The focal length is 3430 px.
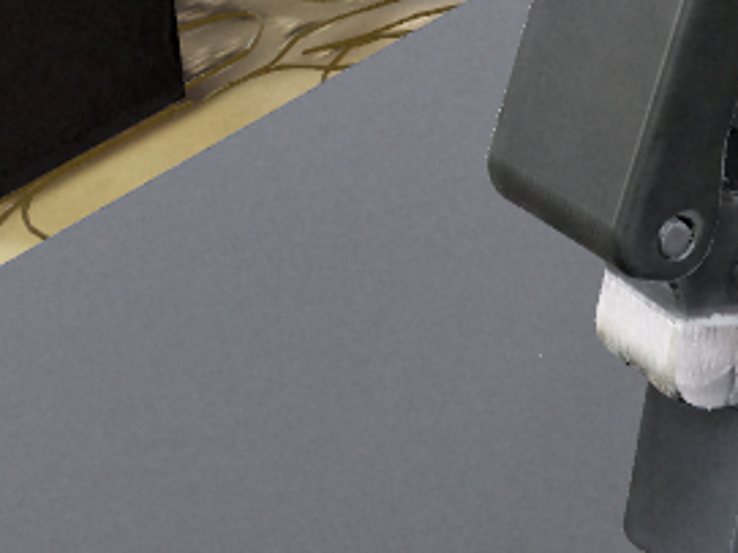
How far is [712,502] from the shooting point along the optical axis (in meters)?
0.403

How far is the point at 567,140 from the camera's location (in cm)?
37.7

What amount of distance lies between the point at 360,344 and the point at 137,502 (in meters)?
0.102

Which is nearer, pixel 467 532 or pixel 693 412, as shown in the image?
pixel 693 412

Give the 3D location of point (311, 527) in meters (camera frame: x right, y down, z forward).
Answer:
(-0.014, 0.063, 0.867)

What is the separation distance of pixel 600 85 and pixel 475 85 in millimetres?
762

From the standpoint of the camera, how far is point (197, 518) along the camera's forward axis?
0.876m

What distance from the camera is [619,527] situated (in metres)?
0.854

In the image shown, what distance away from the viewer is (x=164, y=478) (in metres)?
0.898

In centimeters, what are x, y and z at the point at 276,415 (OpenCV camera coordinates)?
(-2.5, 3.7, 92.6)

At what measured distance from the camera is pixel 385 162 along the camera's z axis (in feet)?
3.546

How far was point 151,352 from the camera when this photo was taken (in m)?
0.969

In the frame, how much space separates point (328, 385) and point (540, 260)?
9.4 centimetres

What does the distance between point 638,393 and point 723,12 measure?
1.837 feet

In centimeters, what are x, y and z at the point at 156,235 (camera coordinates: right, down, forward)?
(-6.5, -1.2, 104.4)

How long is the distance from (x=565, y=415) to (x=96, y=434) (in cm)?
12.6

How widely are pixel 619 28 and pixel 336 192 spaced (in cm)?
69.3

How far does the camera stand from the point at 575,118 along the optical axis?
0.376m

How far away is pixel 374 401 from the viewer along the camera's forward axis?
92.8cm
